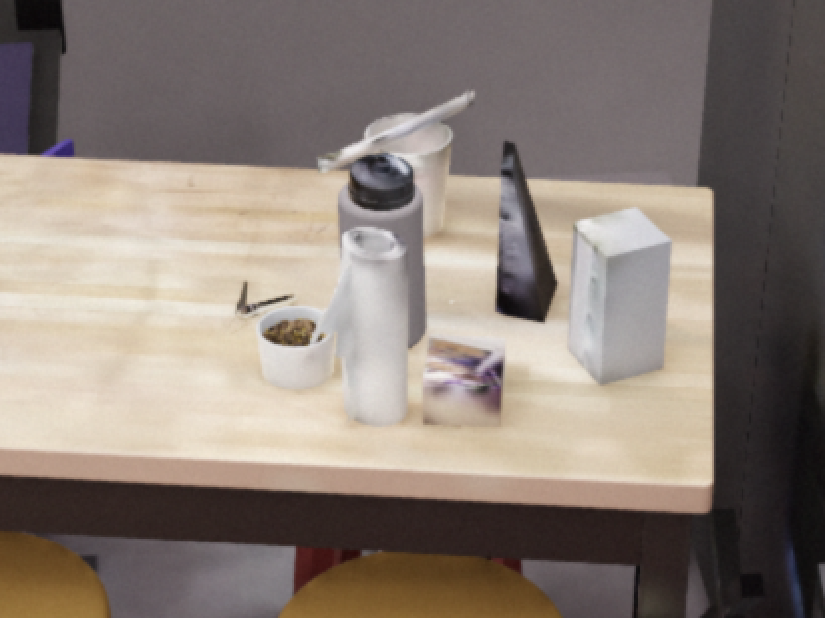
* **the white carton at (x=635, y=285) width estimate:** 11 centimeters
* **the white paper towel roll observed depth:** 231 centimeters
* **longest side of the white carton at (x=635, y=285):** 18 centimeters
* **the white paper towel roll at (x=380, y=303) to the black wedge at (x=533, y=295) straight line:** 28 centimeters
